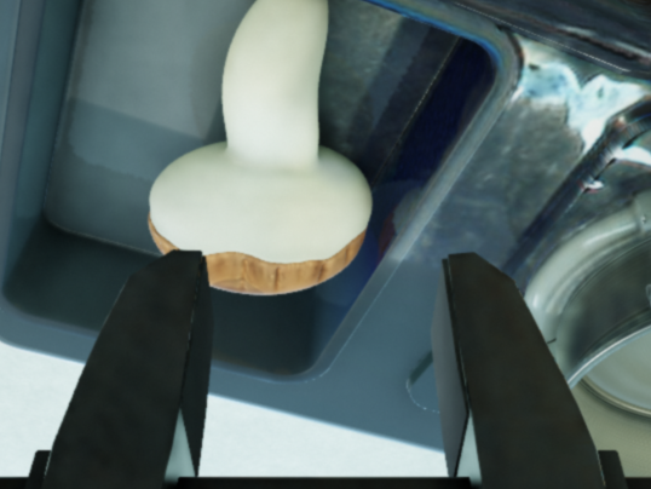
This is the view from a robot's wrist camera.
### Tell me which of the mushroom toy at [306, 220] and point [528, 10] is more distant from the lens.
I think the mushroom toy at [306, 220].

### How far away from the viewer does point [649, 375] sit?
8.5 inches or so.

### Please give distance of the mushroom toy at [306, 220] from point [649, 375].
The distance is about 4.1 inches.

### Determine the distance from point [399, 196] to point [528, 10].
Around 2.5 inches.

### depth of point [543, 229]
Looks like 7.7 inches.

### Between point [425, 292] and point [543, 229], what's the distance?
Roughly 1.5 inches.

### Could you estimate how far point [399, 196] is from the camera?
I'd say 8.1 inches.

